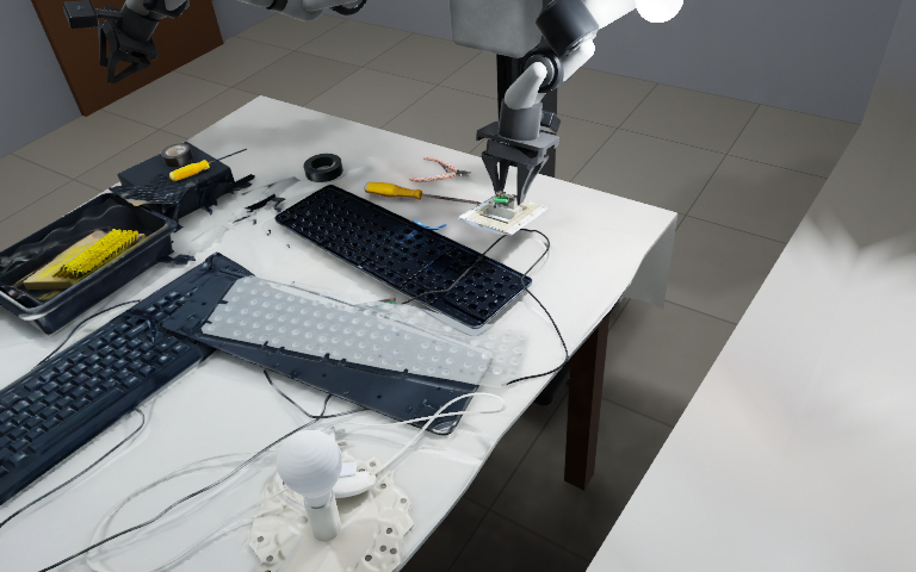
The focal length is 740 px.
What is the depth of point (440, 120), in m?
2.934
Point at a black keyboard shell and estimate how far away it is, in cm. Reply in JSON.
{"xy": [441, 257], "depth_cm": 110.9}
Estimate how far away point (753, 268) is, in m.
2.167
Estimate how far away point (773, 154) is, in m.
2.608
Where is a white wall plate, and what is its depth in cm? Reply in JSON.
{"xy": [502, 215], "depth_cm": 107.9}
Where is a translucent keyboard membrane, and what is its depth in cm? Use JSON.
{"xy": [493, 354], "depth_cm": 95.1}
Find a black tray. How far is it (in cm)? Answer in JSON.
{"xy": [72, 228], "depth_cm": 116.7}
